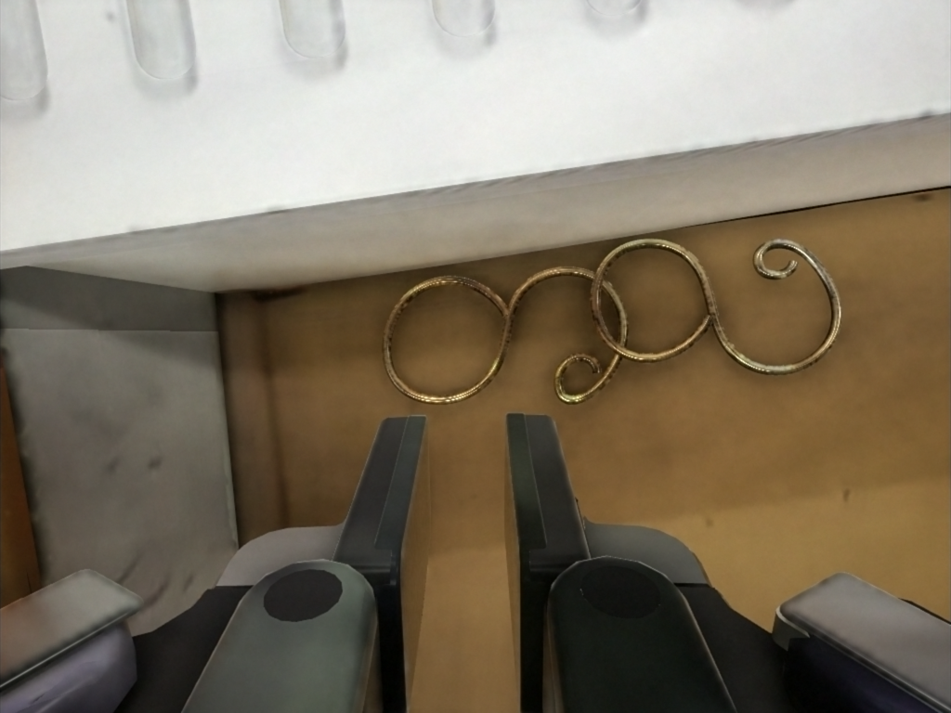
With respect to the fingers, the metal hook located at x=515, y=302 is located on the right.
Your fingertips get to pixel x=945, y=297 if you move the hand 0.131m to the right, 0.012m up and 0.078m forward.
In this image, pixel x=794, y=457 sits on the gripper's right.
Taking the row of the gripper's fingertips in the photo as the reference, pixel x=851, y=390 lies above it.
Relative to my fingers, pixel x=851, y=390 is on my right.
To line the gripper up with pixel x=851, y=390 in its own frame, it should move 0.104m to the right and 0.012m down.
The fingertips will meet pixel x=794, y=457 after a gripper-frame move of 0.088m to the right, 0.029m down and 0.063m forward.
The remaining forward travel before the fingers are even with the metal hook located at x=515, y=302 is 0.083m.
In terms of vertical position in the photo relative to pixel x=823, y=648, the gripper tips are further up.
